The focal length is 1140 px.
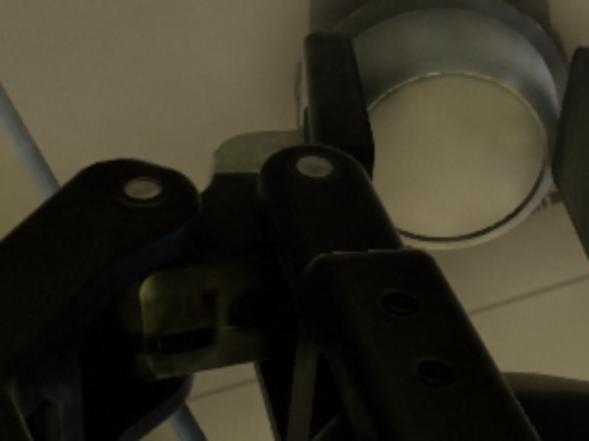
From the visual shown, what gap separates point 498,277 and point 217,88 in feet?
0.204

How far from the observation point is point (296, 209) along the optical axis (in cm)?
11.5

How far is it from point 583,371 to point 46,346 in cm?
14.3

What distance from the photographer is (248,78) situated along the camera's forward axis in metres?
0.184

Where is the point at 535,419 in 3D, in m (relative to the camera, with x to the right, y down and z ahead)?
(0.020, 0.016, 0.096)

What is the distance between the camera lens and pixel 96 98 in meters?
0.185

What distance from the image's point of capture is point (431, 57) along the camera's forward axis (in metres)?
0.165

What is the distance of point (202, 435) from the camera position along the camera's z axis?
0.231 m

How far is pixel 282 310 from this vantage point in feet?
0.409

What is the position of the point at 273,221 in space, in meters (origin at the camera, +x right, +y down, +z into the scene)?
(-0.002, 0.000, 0.116)

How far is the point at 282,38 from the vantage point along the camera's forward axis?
180 millimetres

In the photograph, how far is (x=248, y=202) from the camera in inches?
4.97

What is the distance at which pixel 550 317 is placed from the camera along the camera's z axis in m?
0.211

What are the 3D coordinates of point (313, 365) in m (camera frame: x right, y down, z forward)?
(0.002, 0.013, 0.103)
